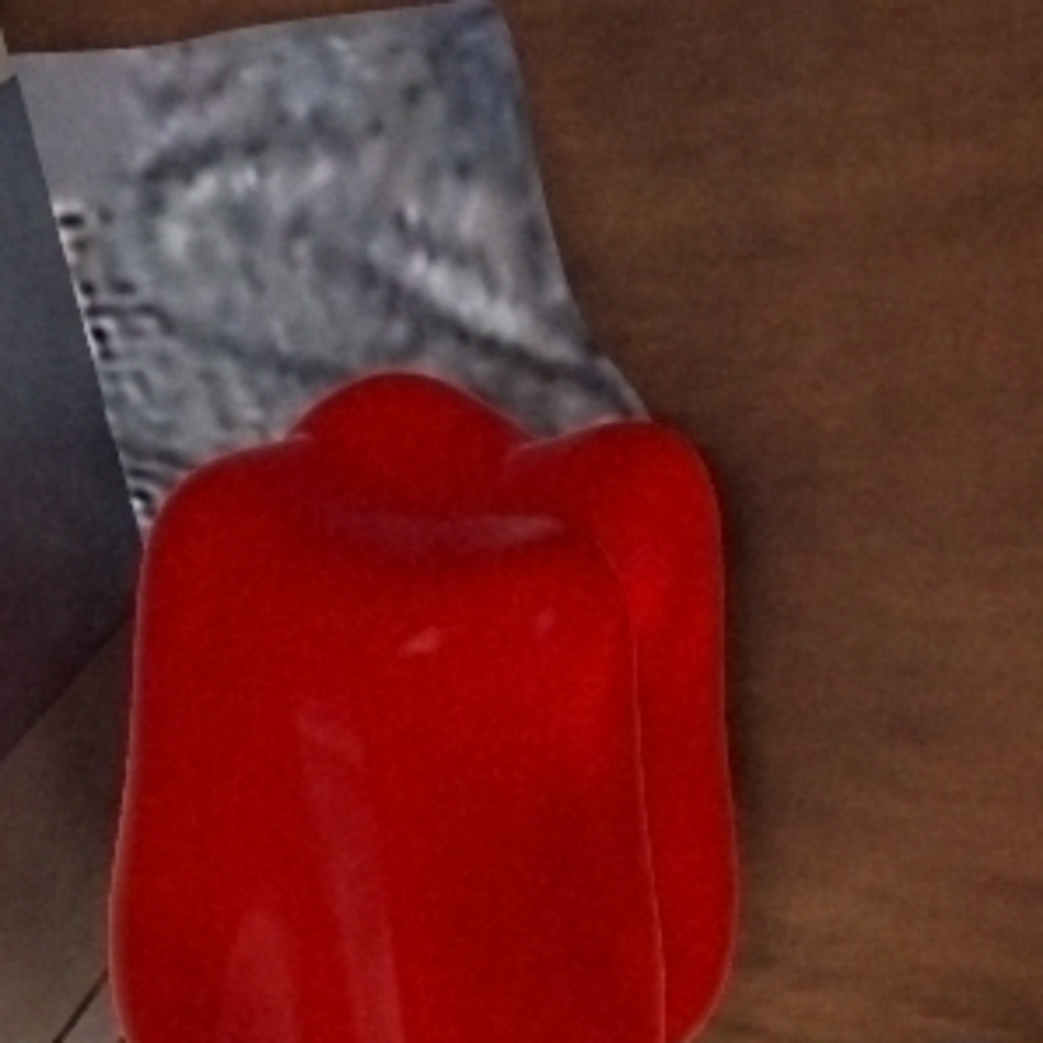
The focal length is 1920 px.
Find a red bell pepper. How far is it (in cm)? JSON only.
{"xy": [530, 792], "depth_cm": 12.8}
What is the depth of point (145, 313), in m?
0.16
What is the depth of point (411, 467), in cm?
14.1
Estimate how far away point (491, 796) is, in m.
0.13
